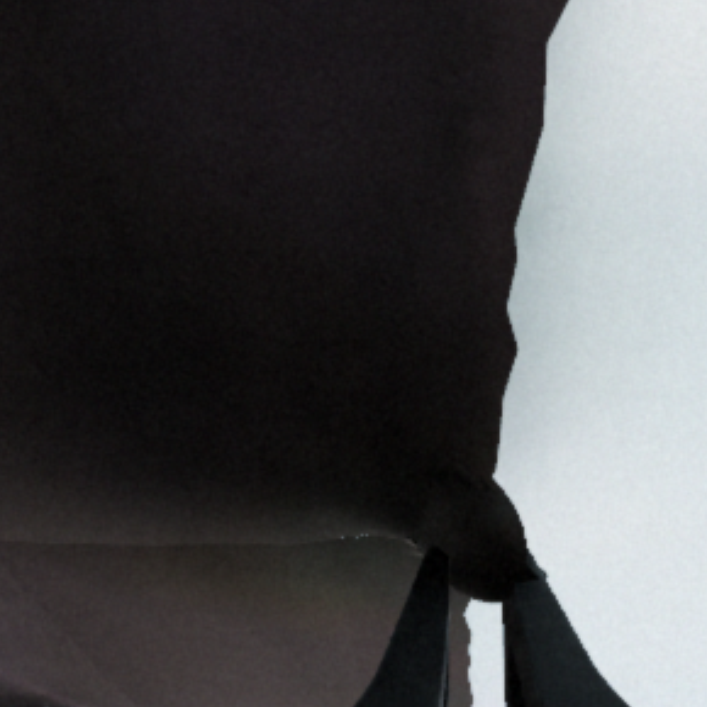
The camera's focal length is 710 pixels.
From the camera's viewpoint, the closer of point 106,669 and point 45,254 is point 45,254.
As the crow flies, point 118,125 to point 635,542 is 5 inches.
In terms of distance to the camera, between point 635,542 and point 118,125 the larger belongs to point 635,542.
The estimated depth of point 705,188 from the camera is 3 inches.
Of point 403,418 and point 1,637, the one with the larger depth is point 1,637.
